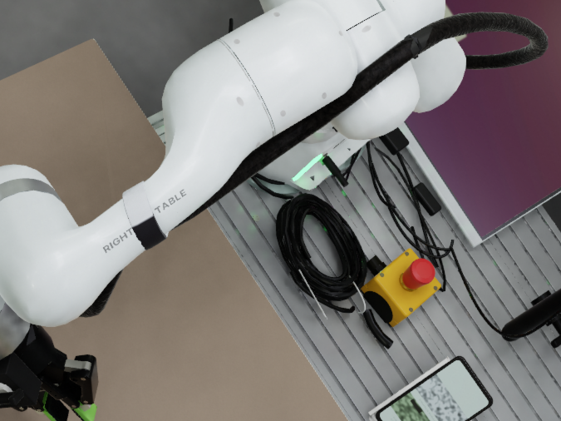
Any idea how far the coiled cables at (x=345, y=270) is from the emergency stop button at (x=386, y=289) (m)? Digits only. 0.06
Say the depth of the surface at (x=425, y=311). (in m) Digits only. 2.34
For this image, is the coiled cables at (x=345, y=270) less than 3.6m away from the camera? yes
In this picture, how far from the camera is the emergency stop button at (x=386, y=289) (m)? Digits only. 2.26
Out of the surface at (x=177, y=378) and the surface at (x=385, y=206), which is closer in? surface at (x=177, y=378)
